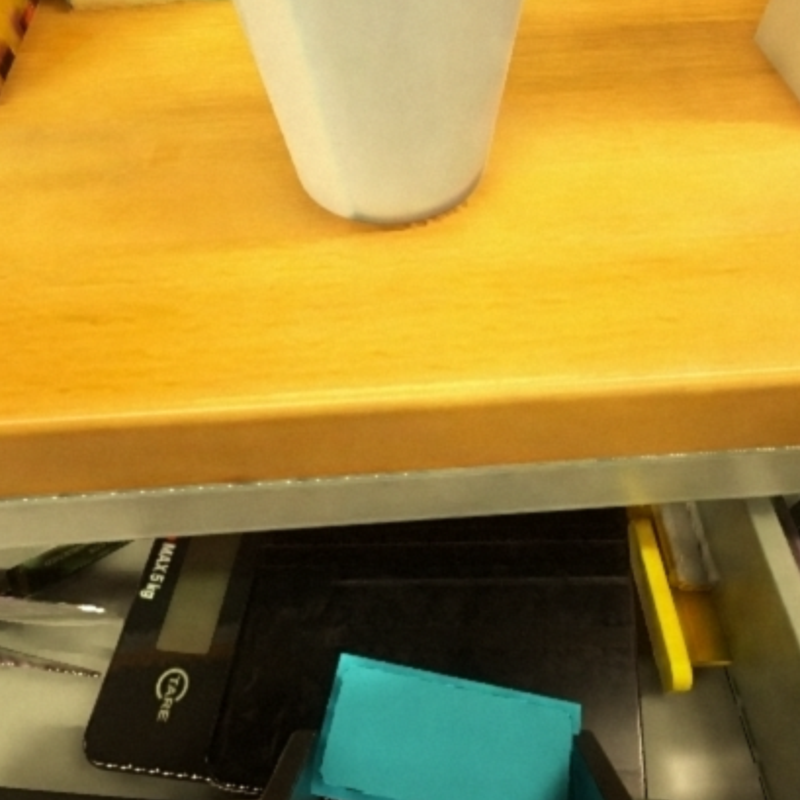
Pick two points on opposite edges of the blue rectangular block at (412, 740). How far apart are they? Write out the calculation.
True size: about 6.1 cm
Opposite edges: (324, 719), (572, 780)
Apparent size = sqrt((572 - 324)^2 + (780 - 719)^2) = 255 px
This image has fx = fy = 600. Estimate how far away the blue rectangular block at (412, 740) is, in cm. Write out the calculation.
Depth = focal length * true size / apparent size = 600 * 6.1 / 255 = 14.4 cm
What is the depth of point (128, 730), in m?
0.21
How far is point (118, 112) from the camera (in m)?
0.20
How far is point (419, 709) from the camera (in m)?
0.15
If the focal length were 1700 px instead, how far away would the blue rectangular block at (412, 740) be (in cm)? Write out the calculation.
Depth = focal length * true size / apparent size = 1700 * 6.1 / 255 = 40.7 cm
